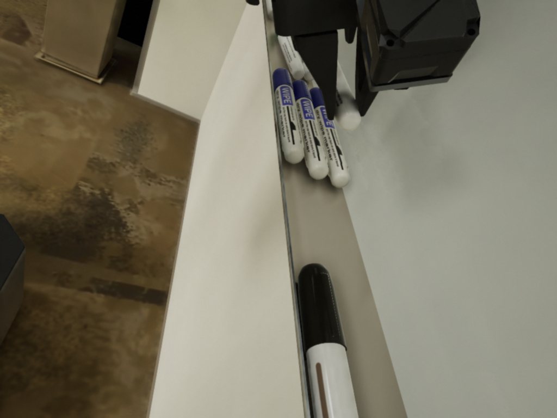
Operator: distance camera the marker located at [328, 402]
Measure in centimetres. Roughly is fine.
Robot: Approx. 14 cm.
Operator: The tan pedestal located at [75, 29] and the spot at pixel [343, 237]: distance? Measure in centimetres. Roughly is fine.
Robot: Approx. 163 cm.
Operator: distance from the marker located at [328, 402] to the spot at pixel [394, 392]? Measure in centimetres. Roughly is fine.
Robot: Approx. 5 cm.
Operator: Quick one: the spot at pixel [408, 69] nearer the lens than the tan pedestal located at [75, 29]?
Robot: Yes.
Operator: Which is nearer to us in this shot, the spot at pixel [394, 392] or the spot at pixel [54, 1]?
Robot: The spot at pixel [394, 392].
